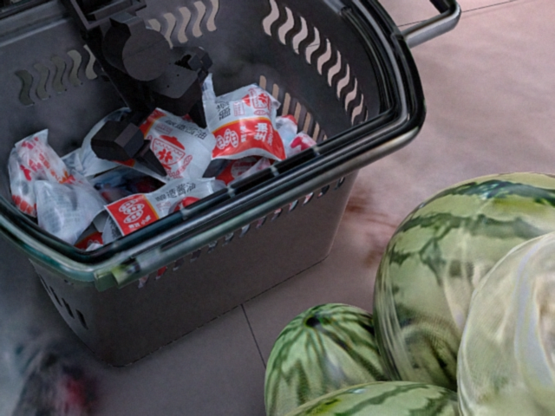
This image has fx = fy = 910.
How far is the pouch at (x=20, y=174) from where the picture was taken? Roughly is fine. Maybe 1.11 metres.
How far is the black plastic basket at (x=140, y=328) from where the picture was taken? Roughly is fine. Maybe 1.10 metres.
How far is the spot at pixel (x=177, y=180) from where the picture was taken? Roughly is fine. Maybe 1.15 metres.
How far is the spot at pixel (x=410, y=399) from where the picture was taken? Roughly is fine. Maybe 0.73 metres.
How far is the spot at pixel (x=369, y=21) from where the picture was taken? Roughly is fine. Maybe 1.07 metres.
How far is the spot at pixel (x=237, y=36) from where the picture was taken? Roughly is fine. Maybe 1.24 metres.
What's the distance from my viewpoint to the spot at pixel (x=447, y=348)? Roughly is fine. It's about 0.78 metres away.
